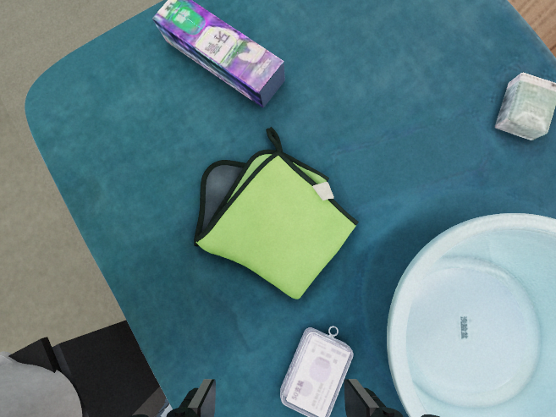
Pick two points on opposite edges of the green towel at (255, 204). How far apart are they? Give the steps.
Real size ≈ 20.3 cm
Endpoints: (208, 166), (327, 263)
Size in pixels = √((327 − 208)² + (263 − 166)²) = 154 px
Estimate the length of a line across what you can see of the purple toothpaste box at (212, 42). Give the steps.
Real size ≈ 18.7 cm
Endpoints: (161, 7), (279, 88)
Size in pixels = √((279 − 161)² + (88 − 7)²) = 143 px
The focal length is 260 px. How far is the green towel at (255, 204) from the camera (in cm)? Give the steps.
Distance = focal length × real size ÷ size in pixels = 260 × 20.3 ÷ 154 = 34.3 cm
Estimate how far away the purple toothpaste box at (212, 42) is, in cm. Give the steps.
Distance = focal length × real size ÷ size in pixels = 260 × 18.7 ÷ 143 = 34.0 cm
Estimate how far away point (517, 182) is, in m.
0.354
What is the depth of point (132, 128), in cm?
37.5
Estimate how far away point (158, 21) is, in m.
0.347
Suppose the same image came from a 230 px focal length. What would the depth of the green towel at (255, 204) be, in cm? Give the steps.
Distance = focal length × real size ÷ size in pixels = 230 × 20.3 ÷ 154 = 30.3 cm
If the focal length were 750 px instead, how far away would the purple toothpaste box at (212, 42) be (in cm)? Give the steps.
Distance = focal length × real size ÷ size in pixels = 750 × 18.7 ÷ 143 = 98.1 cm
